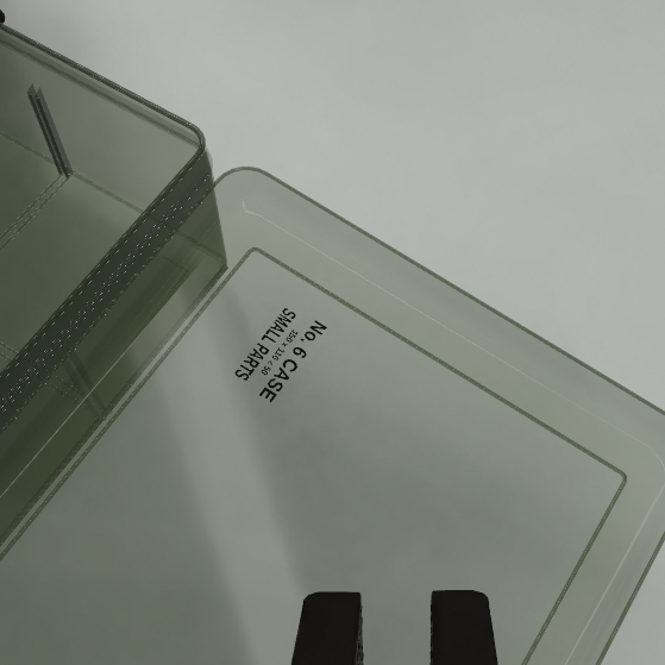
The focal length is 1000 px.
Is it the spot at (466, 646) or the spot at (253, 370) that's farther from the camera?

The farther one is the spot at (253, 370).

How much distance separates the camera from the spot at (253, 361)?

212 mm.

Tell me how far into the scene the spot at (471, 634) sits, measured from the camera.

It's 119 mm away.

